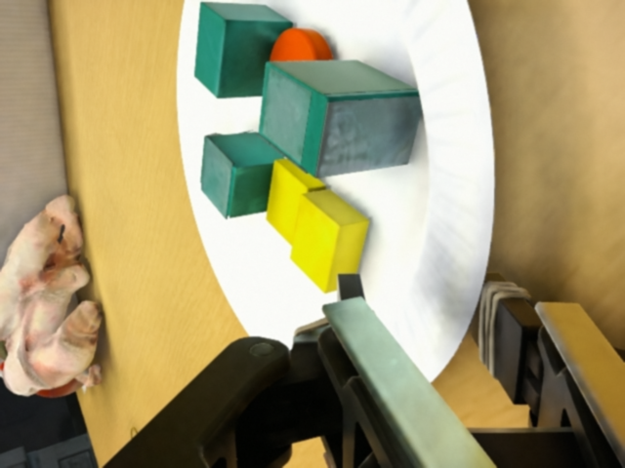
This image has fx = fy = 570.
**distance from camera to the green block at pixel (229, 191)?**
25.3 cm

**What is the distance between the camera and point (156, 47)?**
37.7 cm

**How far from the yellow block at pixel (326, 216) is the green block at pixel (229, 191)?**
5.7 cm

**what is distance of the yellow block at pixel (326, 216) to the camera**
21.7 cm

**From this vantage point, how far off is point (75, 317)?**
63.7 cm

